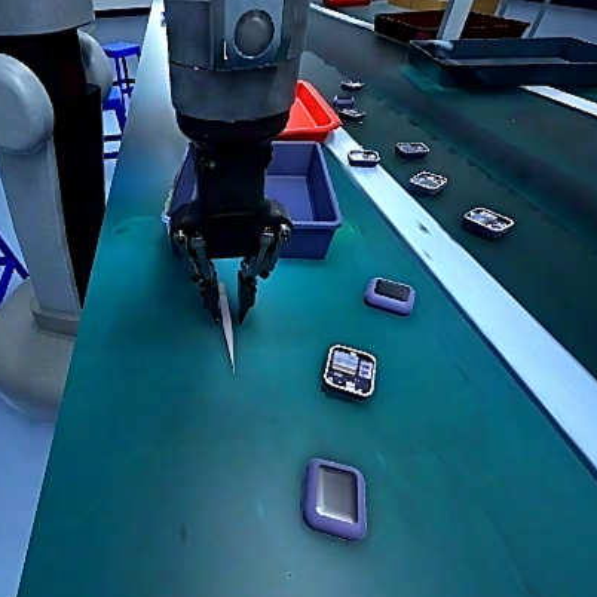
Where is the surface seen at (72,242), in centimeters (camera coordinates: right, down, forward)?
(-50.5, -12.1, 67.6)

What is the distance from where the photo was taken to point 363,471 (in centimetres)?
28.1

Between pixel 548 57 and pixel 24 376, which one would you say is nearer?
pixel 24 376

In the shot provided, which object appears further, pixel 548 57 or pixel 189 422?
pixel 548 57

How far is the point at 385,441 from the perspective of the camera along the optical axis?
11.86 inches

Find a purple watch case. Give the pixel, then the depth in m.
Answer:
(400,299), 0.400 m

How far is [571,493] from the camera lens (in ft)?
1.003

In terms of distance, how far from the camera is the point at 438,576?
24.6 centimetres

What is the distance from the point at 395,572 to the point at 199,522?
0.389 ft

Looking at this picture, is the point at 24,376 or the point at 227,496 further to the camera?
the point at 24,376

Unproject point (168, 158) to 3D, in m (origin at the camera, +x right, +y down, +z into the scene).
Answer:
(-0.251, -0.253, 0.611)

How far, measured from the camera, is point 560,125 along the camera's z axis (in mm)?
861

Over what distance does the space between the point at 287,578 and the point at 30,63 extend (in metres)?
0.716

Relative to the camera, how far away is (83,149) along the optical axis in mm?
610

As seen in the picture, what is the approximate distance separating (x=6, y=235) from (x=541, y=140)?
1.987 metres

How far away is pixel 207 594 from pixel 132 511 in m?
0.066

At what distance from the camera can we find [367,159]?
625 mm

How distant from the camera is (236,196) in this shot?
0.236 metres
